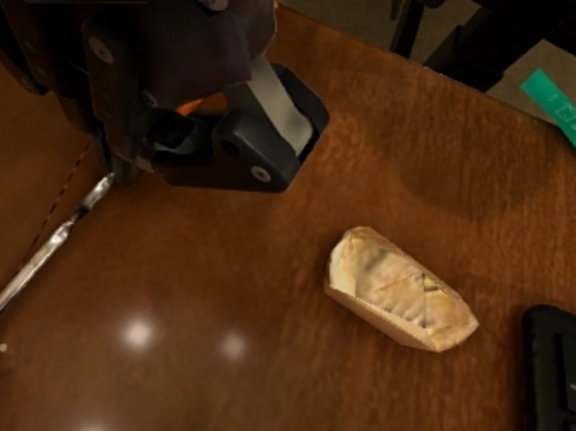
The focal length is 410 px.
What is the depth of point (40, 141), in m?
0.191
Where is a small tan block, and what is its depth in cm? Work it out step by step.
Pixel: (423, 301)
Endpoints: (333, 249), (462, 341)
Span in pixels = sqrt((462 - 333)^2 + (341 - 249)^2) = 158 px
Actual span: about 7.1 cm
Depth = focal length * actual span / span in pixels = 410 * 7.1 / 158 = 18.4 cm
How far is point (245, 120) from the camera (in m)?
0.099
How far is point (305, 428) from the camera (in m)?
0.177
